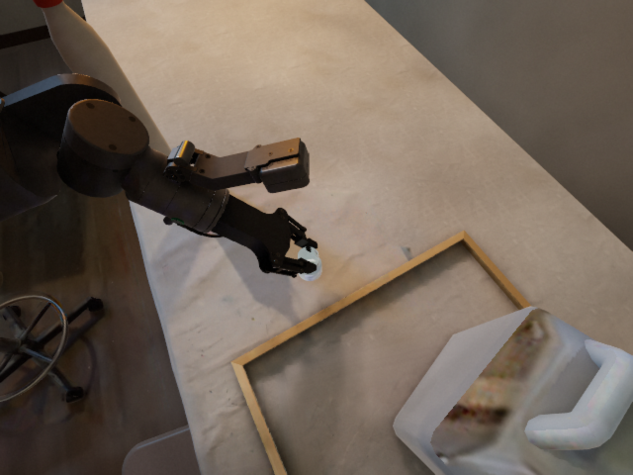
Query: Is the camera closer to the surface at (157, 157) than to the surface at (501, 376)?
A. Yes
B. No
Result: B
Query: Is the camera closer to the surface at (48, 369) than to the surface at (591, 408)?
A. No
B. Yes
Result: A
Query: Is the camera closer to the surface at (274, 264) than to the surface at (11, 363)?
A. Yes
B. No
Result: A
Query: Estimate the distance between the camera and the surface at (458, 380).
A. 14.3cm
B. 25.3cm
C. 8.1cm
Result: B
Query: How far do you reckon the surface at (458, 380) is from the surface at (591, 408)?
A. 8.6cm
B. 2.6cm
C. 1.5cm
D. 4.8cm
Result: A
